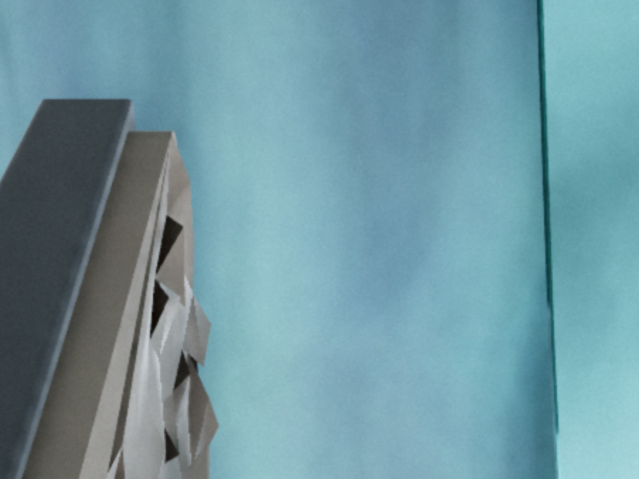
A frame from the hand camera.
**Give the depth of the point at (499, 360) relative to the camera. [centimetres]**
13.8 cm

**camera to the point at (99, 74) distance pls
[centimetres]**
13.5 cm

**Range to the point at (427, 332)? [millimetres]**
141 mm

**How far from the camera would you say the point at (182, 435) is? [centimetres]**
9.7 cm

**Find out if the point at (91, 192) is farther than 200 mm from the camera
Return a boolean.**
false

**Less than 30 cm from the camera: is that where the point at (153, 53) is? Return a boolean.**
true

